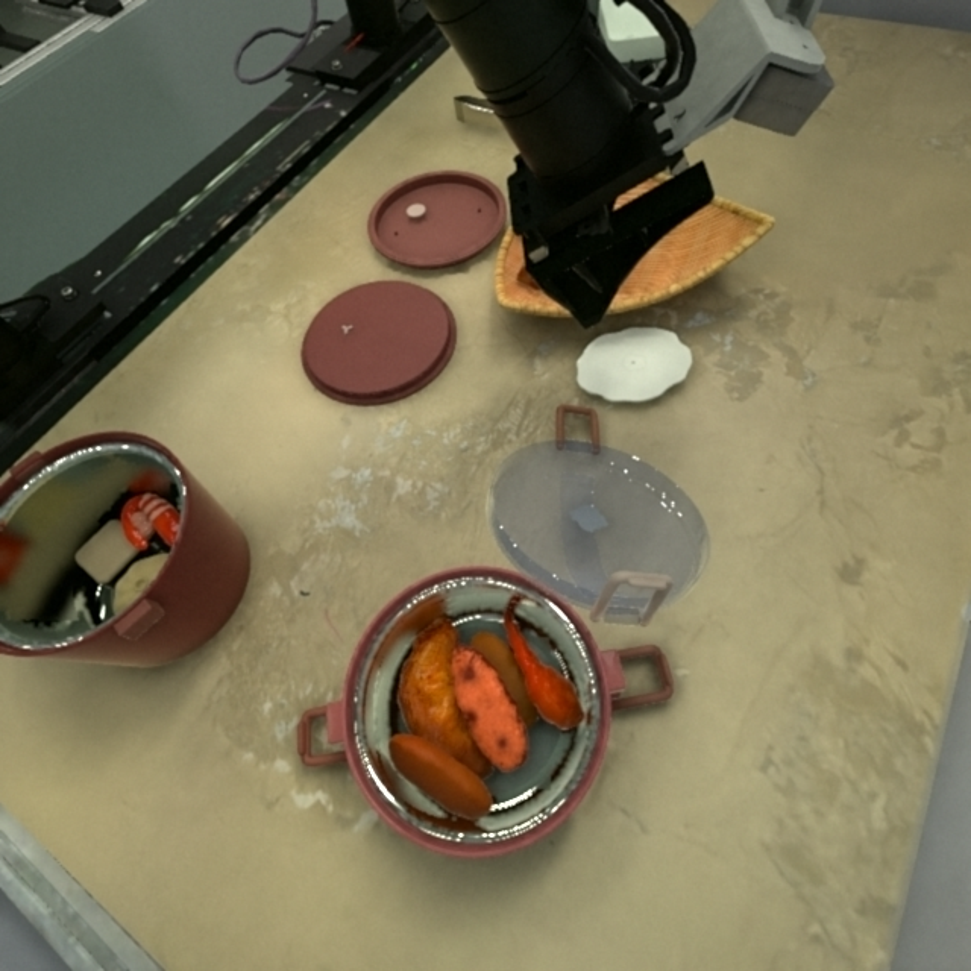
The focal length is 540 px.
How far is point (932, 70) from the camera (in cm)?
59.3
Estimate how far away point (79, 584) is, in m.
0.392
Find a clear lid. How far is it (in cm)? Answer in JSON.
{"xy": [645, 536], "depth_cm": 35.9}
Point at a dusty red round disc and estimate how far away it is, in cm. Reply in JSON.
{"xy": [442, 237], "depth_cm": 54.9}
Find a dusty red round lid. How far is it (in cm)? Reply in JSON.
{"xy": [377, 325], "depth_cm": 48.9}
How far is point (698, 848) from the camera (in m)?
0.300
